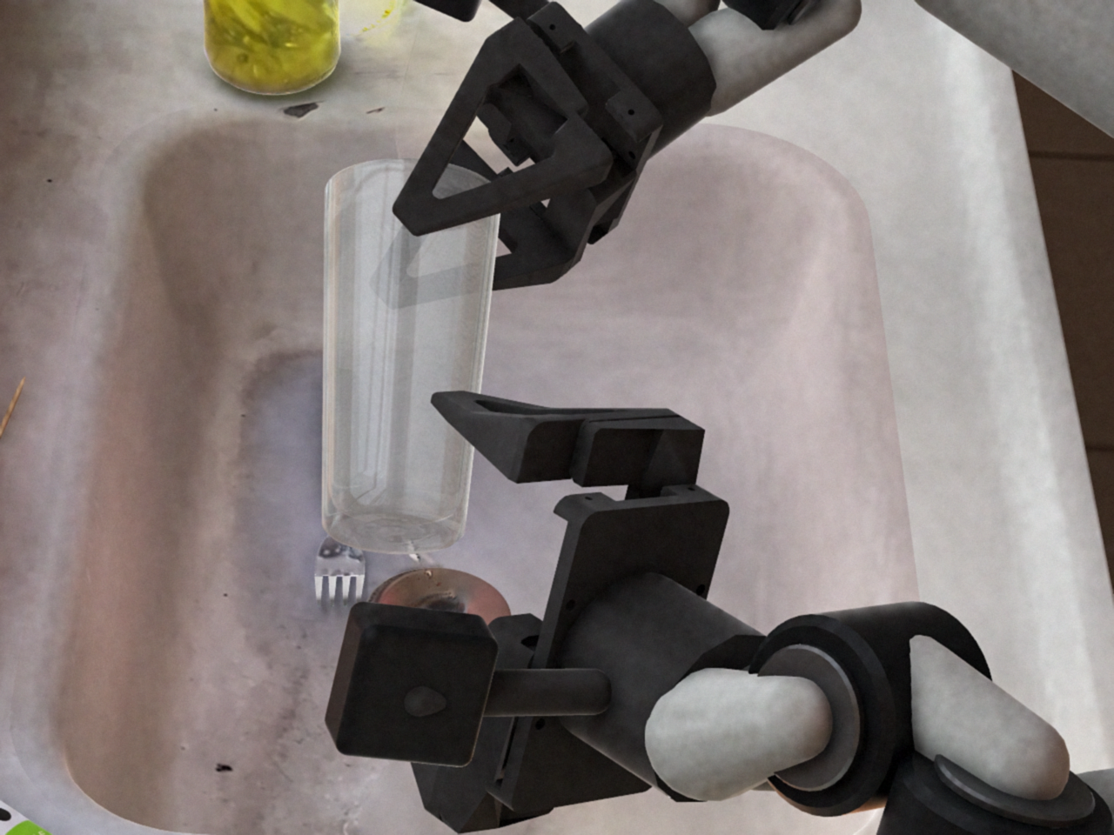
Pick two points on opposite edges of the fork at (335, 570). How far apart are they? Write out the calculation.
Real size ≈ 2.1 cm
Edges: (315, 570), (364, 570)
Size in pixels = 364 − 315 = 49 px
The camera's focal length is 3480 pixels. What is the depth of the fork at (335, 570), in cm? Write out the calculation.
Depth = focal length × real size ÷ size in pixels = 3480 × 2.1 ÷ 49 = 149.1 cm
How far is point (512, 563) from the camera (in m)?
1.50
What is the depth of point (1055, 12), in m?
1.38
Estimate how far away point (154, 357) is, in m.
1.53
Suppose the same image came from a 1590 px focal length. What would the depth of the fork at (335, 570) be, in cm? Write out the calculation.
Depth = focal length × real size ÷ size in pixels = 1590 × 2.1 ÷ 49 = 68.1 cm
